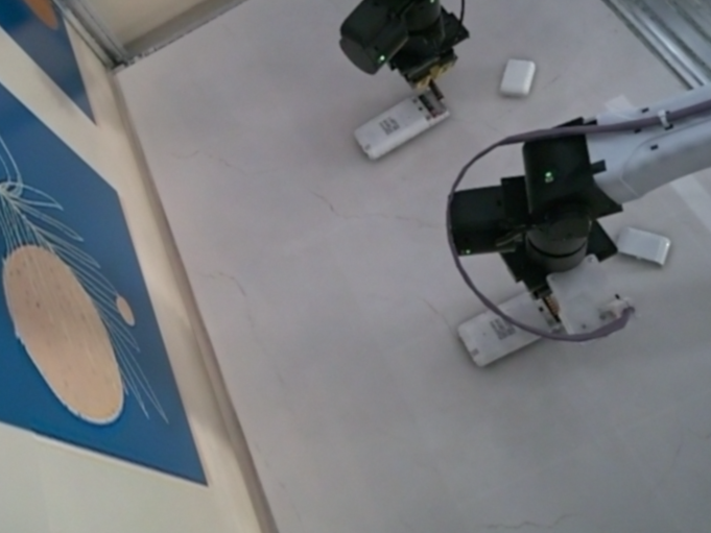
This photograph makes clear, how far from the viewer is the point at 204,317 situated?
1.002 m

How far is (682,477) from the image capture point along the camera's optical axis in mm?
808

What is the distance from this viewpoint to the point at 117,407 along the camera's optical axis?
0.647 m

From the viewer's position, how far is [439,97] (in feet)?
3.287

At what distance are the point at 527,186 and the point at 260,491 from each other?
51.0cm

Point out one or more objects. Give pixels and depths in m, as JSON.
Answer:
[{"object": "white remote control", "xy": [380, 131], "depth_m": 1.030}]

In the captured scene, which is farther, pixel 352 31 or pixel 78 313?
pixel 352 31

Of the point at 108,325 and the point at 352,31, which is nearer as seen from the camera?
the point at 108,325

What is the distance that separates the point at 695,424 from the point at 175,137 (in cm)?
81.4

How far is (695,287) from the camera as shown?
0.878 meters

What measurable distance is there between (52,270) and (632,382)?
2.081 feet

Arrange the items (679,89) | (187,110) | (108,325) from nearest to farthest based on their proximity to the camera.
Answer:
(108,325) → (679,89) → (187,110)

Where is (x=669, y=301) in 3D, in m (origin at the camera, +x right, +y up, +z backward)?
(0.358, -0.039, -0.878)

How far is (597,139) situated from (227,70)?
0.737m

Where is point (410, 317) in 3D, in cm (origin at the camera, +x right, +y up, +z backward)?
(6.8, -6.4, -93.7)

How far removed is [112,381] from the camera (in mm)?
661

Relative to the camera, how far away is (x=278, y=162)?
107.4 cm

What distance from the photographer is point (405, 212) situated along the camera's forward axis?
996 millimetres
